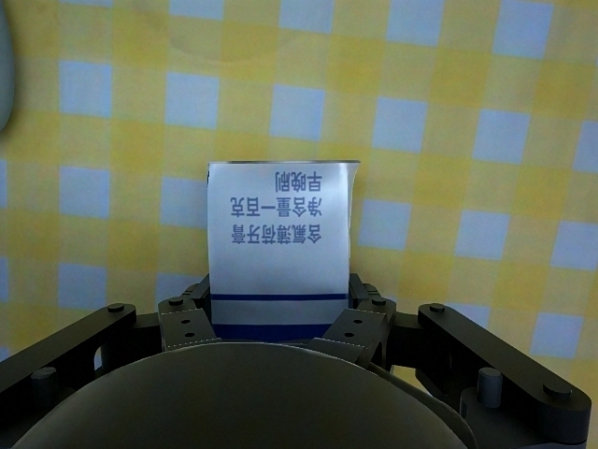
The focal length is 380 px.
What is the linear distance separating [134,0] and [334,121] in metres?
0.118

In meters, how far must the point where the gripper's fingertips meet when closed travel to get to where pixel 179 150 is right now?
0.097

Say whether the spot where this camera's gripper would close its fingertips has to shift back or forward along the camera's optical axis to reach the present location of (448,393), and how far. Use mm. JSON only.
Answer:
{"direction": "back", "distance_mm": 62}

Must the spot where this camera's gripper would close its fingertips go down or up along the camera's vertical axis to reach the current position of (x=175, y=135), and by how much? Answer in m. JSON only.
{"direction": "up", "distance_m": 0.081}

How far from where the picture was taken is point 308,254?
0.463 ft

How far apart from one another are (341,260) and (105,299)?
0.499 feet

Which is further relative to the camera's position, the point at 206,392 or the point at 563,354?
the point at 563,354

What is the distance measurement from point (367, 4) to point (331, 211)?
12.4 cm

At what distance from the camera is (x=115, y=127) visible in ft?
0.669

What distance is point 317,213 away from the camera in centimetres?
13.8

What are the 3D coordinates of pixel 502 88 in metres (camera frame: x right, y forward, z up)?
(0.108, 0.203, 0.072)

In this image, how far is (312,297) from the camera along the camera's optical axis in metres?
0.144

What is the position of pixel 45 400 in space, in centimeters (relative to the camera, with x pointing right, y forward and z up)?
(-5.8, 8.8, -4.1)

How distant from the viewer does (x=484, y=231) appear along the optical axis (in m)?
0.215

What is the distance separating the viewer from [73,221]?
0.695 feet

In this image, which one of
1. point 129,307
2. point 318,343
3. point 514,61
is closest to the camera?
point 318,343

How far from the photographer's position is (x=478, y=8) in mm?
196

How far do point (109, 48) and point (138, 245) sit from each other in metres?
0.105

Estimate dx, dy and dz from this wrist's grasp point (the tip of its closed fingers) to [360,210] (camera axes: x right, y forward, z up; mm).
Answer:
(42, 37, 41)

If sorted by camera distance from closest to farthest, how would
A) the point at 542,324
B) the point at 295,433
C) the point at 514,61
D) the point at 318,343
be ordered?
the point at 295,433 → the point at 318,343 → the point at 514,61 → the point at 542,324

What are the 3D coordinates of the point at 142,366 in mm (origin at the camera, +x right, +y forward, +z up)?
(-19, 46, -17)

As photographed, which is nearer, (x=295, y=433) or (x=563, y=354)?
(x=295, y=433)

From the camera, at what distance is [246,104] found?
20.3 centimetres

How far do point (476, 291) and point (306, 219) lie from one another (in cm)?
13.6

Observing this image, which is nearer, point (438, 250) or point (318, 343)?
point (318, 343)

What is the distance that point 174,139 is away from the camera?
20.5 centimetres
